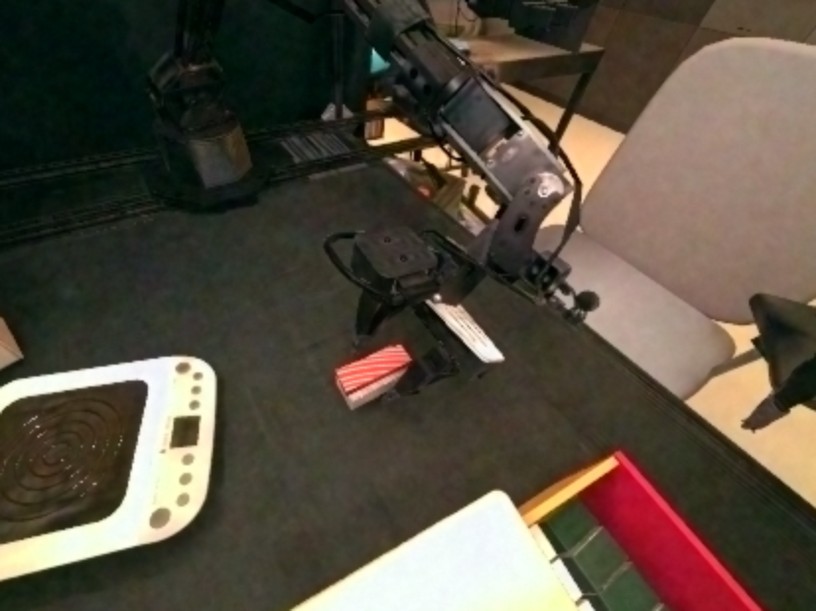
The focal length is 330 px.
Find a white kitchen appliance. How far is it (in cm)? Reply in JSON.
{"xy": [140, 446], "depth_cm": 26.9}
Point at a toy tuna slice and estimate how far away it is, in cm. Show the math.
Position in the image: (371, 369)
Endpoints: (341, 382), (407, 354)
Size in pixels = sqrt((407 - 341)**2 + (382 - 354)**2) = 72 px
Actual size ~ 7.5 cm
Depth = focal length * actual size / size in pixels = 330 * 7.5 / 72 = 34.4 cm
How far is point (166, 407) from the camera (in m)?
0.29
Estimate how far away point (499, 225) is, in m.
0.25
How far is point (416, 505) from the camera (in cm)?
28.5
